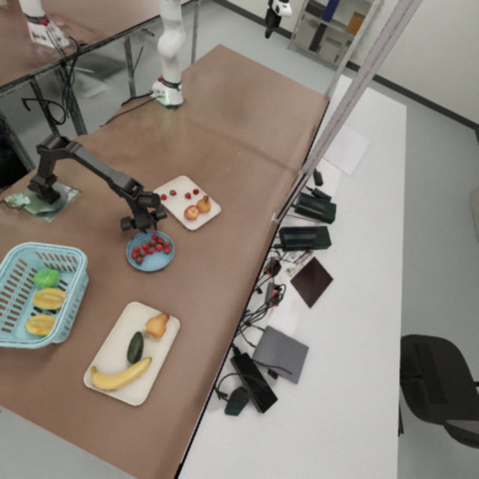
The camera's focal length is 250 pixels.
width of the small computer @ (269, 356) (centimeters): 20
the orange pear @ (153, 324) width estimate (centimeters): 8
closer to viewer the light blue basket @ (66, 311) vs the small computer @ (269, 356): light blue basket
